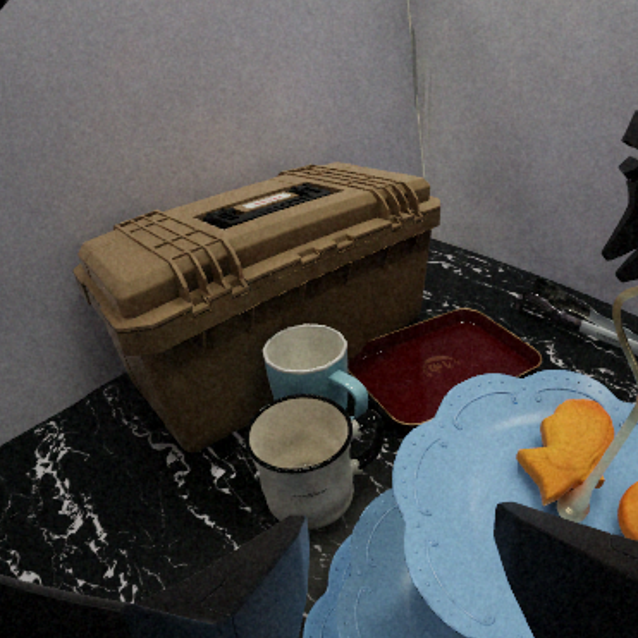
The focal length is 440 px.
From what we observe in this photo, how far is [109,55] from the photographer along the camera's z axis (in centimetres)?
44.8

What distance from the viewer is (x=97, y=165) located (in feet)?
1.620

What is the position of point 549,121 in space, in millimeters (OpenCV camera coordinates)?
(382, -351, 627)

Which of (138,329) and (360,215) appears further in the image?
(360,215)

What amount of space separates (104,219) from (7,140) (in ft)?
0.561

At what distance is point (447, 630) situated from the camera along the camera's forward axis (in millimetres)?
196

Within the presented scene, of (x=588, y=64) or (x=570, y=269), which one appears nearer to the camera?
(x=588, y=64)

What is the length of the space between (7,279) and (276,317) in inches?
13.78

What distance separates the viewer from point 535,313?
0.655 m

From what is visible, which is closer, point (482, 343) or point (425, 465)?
point (425, 465)

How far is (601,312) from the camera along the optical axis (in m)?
0.649

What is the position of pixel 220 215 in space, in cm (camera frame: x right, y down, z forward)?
(-11.1, -11.7, 47.8)

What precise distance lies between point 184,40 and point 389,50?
44.0 cm

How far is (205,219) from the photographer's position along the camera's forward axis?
47.2cm

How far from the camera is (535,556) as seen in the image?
0.228 ft

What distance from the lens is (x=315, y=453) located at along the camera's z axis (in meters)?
0.423

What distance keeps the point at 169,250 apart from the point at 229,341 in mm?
106
